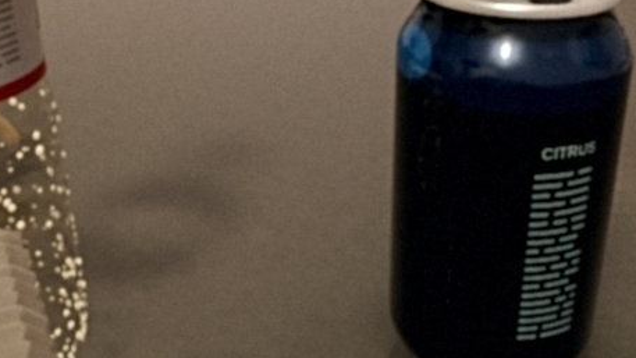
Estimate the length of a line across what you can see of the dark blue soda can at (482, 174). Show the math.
Actual size ≈ 6.2 cm
Edges: (392, 161), (613, 193)
Size in the image = √((613 − 392)² + (193 − 161)²) = 223 px
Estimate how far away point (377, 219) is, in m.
0.344
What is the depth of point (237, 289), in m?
0.297
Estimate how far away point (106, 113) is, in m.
0.454
